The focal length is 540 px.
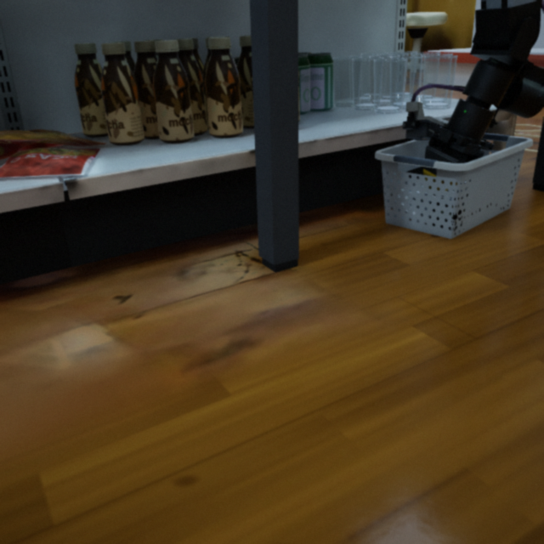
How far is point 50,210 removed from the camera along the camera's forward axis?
0.765 metres

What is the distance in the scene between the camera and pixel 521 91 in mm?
808

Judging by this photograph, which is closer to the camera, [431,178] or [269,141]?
[269,141]

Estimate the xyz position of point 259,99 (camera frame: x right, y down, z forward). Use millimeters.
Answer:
(-16, -217, 685)

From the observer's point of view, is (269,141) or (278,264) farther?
(278,264)

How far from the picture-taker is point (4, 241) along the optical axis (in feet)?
2.452

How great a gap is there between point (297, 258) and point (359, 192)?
345 mm

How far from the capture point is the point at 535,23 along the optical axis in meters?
0.760

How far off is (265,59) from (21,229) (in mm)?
405

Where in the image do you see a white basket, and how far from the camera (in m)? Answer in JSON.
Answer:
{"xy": [490, 189], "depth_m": 0.881}

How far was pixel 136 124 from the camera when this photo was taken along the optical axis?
0.879 metres

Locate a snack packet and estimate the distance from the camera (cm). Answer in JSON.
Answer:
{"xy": [59, 136], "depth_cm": 87.1}

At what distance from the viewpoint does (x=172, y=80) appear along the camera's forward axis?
84.2cm

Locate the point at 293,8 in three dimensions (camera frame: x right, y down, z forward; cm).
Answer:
(2.6, -31.1, 64.1)

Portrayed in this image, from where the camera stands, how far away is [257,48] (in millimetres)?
661

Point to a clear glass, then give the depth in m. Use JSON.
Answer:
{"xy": [386, 100], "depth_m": 1.058}

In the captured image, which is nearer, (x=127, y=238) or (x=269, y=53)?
(x=269, y=53)

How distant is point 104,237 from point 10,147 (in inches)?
7.38

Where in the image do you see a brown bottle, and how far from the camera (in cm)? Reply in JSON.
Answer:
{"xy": [171, 71], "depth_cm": 84.0}

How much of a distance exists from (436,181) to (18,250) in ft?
2.026

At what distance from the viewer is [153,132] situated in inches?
36.09
